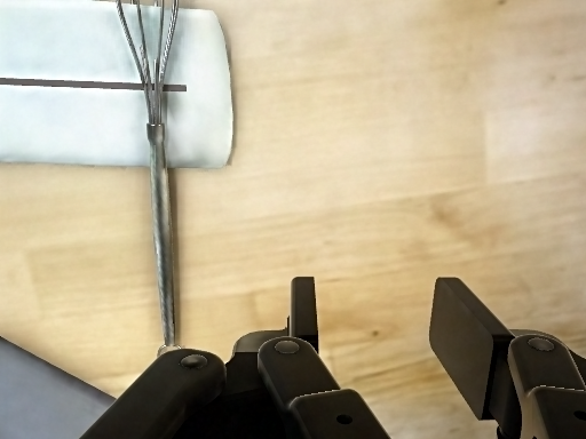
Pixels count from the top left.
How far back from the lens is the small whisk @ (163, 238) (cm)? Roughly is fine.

I'd say 25cm.

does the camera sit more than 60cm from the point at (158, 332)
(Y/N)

N

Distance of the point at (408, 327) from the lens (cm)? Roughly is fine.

Its depth is about 28cm.

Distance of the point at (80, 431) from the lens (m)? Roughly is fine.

About 0.25m from the camera.

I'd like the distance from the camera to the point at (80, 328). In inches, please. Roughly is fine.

Approximately 11in.

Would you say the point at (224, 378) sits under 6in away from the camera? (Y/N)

Y

